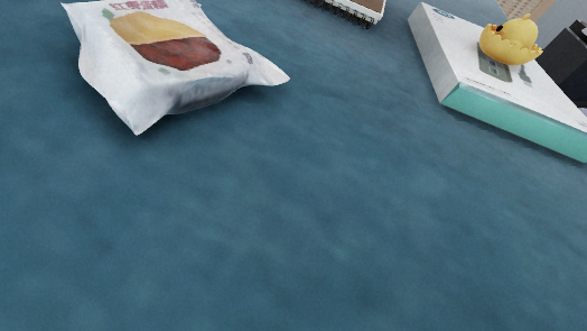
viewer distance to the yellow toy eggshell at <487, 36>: 38 centimetres
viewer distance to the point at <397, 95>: 31 centimetres
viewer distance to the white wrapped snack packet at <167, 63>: 17 centimetres
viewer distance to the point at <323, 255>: 17 centimetres
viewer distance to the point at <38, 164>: 13 centimetres
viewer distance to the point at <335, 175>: 21 centimetres
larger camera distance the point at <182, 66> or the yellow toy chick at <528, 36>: The yellow toy chick at <528, 36>
